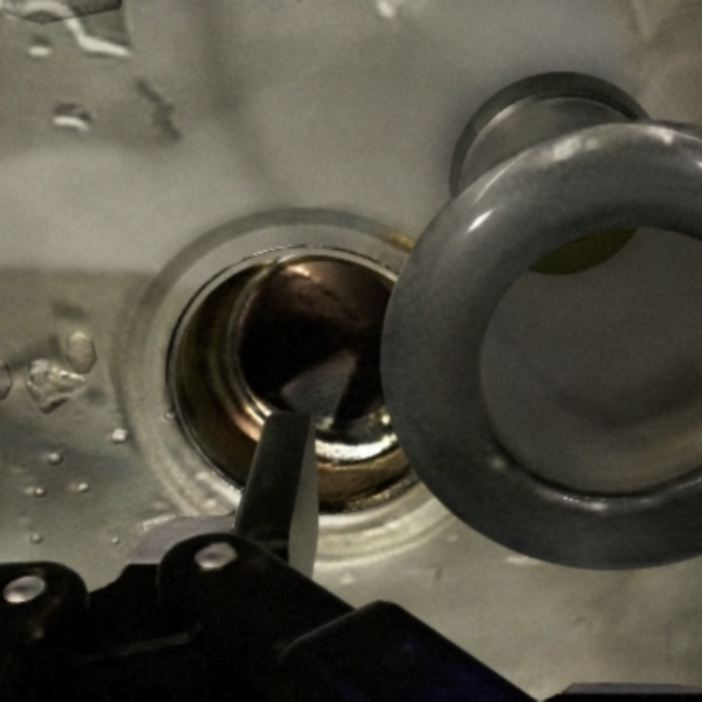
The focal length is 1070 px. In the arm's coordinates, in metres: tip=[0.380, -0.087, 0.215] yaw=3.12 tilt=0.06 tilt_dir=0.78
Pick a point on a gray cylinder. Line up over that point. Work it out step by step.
Gray cylinder: pixel (657, 424)
Spot straight below the gripper: (528, 205)
Error right in the image ≈ 0.019 m
Error up in the image ≈ -0.017 m
Image right, in the arm's axes = (cos(yaw), sin(yaw)) = (cos(3.12), sin(3.12)) = (-1.000, 0.022)
Image up, in the arm's axes = (-sin(yaw), cos(yaw)) = (-0.022, -1.000)
Move = error right × image right + error up × image up = 0.019 × (-1.000, 0.022) + (-0.017) × (-0.022, -1.000) = (-0.019, 0.017) m
New position = tip + move = (0.380, -0.087) + (-0.019, 0.017) = (0.361, -0.070) m
Distance to move = √((-0.019)² + 0.017²) = 0.025 m
Lined up already (within 0.02 m)? 0.025 ≥ 0.02, so no
